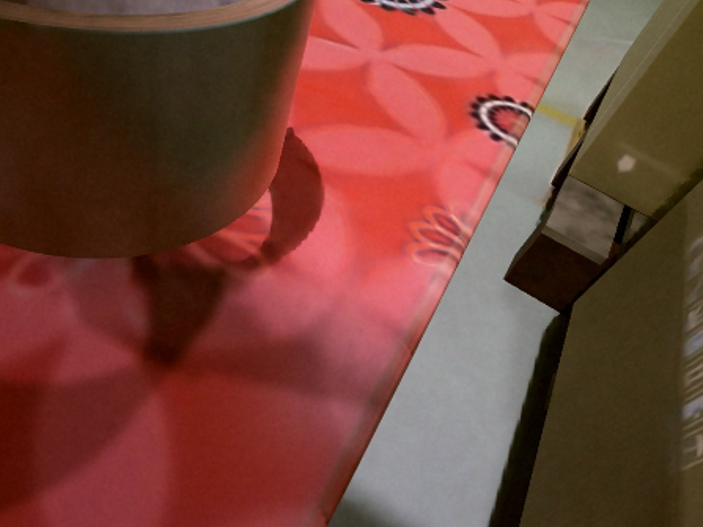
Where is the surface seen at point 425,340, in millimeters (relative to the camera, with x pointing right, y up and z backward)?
(141, -154, -1115)

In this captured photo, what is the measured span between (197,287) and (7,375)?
1.91 inches

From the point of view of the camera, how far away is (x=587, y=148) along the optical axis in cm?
124.9

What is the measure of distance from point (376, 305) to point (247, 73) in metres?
0.082

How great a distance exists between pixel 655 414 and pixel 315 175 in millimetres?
567

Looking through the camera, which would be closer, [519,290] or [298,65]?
[298,65]

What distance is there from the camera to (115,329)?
0.406 feet

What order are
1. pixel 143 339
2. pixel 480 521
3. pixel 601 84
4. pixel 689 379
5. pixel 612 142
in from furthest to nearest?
pixel 601 84, pixel 612 142, pixel 480 521, pixel 689 379, pixel 143 339

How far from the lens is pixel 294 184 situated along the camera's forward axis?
0.573 feet

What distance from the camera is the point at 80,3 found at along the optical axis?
134mm

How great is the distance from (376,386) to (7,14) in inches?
4.24

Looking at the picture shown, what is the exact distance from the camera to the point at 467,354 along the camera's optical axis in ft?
3.686

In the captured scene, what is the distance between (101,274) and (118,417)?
0.040m

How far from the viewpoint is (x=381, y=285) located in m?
0.157

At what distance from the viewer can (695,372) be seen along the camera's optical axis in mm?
586

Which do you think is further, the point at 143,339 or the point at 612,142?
the point at 612,142

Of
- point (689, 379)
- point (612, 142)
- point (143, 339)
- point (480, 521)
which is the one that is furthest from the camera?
point (612, 142)

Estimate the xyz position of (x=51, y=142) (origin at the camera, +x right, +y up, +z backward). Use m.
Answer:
(-0.046, 0.019, -0.077)

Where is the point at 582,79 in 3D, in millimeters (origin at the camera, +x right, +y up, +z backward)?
(836, 682, -2107)

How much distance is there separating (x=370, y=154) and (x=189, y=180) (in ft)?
0.363

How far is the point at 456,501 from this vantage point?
922 mm

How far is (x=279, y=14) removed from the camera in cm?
8.3

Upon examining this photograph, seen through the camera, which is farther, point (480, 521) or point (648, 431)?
point (480, 521)
